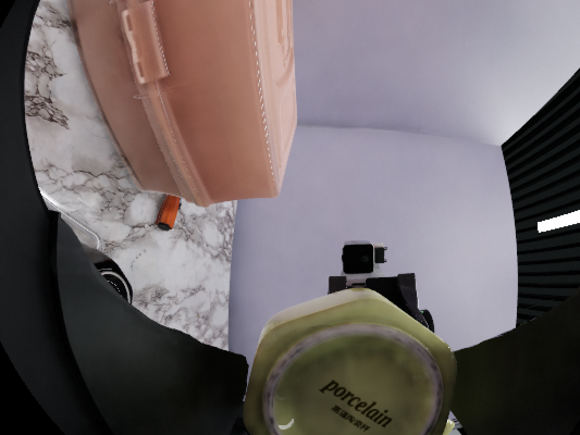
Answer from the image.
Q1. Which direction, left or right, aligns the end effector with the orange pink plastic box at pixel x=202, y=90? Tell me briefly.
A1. Left, judging by the image.

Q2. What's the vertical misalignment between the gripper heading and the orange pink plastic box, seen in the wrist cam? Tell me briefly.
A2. The orange pink plastic box is 14.3 centimetres up.

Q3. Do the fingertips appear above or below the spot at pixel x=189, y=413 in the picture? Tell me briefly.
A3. In the picture, the fingertips are above the spot at pixel x=189, y=413.

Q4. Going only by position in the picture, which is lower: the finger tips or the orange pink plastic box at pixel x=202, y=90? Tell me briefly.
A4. The finger tips are lower in the picture.

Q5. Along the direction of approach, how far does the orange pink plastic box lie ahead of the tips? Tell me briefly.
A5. Still 11.0 centimetres.

